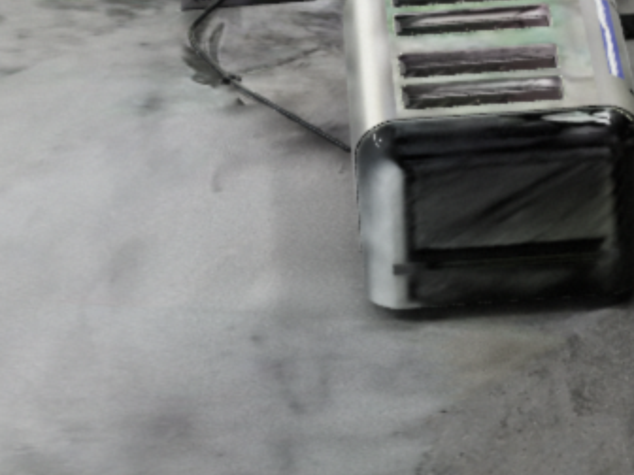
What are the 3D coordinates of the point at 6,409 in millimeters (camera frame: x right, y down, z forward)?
(-257, 143, 2488)

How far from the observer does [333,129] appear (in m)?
2.787

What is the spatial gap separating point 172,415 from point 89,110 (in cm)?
46.6

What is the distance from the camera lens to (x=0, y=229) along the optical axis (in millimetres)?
2692

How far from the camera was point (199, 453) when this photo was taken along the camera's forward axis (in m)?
2.428

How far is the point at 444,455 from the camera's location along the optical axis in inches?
94.76

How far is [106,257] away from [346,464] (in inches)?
14.23

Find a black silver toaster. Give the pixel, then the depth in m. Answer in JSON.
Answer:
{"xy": [550, 204], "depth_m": 2.480}

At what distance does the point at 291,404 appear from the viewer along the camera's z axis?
8.105ft

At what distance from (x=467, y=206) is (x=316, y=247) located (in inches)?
8.21

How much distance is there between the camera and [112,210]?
2.705 meters

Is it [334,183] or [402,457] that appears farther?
[334,183]

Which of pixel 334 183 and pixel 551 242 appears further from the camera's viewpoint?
pixel 334 183

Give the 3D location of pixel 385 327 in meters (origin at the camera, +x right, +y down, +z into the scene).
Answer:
(0.059, 0.077, 2.544)

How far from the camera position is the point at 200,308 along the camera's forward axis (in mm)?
2581

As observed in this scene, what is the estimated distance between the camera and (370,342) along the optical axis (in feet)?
8.298

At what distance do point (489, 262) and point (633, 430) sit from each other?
201 millimetres
